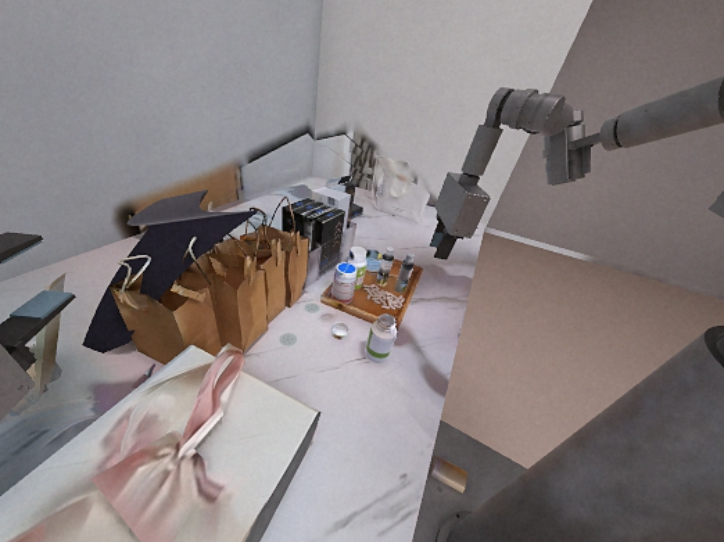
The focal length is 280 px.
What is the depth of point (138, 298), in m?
0.422
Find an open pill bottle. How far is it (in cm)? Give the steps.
Location: (383, 347)
Endpoints: (373, 361), (389, 314)
Size in pixels = √((389 - 373)² + (361 - 314)²) = 50 px
True size ≈ 9.7 cm
Distance = focal length × true size / size in pixels = 280 × 9.7 / 50 = 54.3 cm
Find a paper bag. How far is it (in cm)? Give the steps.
Location: (174, 333)
Endpoints: (122, 316), (210, 298)
Size in pixels = √((210 - 122)² + (316 - 298)²) = 90 px
True size ≈ 14.9 cm
Distance = focal length × true size / size in pixels = 280 × 14.9 / 90 = 46.4 cm
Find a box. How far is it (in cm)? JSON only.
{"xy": [104, 534], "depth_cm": 24.6}
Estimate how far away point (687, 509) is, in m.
0.218
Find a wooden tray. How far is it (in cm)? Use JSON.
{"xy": [366, 308], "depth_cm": 66.1}
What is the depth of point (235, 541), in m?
0.251
